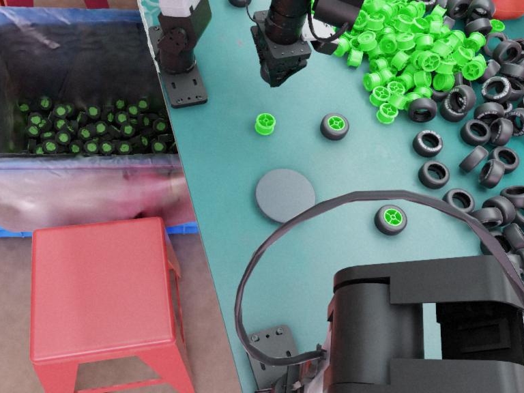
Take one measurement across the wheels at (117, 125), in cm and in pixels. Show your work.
Actual size ≈ 44.7 cm
Opposite edges: (27, 125), (167, 125)
Size in the image = 167 - 27 = 140 px
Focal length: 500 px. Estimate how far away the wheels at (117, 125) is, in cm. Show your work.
Depth = focal length × actual size / size in the image = 500 × 44.7 / 140 = 159.6 cm
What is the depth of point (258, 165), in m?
0.86
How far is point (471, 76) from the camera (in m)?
0.95
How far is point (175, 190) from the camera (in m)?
1.19
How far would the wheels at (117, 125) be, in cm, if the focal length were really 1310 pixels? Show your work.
Depth = focal length × actual size / size in the image = 1310 × 44.7 / 140 = 418.3 cm
